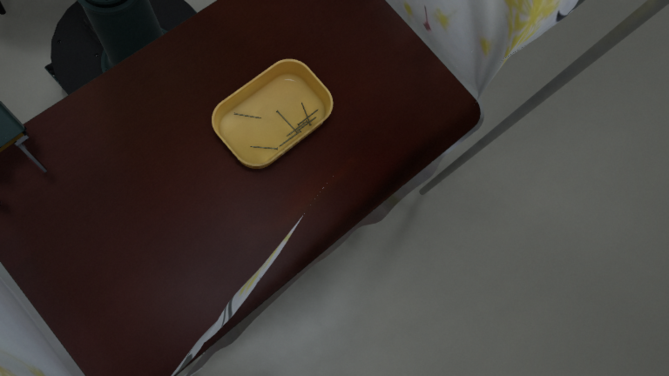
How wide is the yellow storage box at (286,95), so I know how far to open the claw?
168 millimetres
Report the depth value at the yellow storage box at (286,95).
1191 millimetres
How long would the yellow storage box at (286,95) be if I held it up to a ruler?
245 millimetres
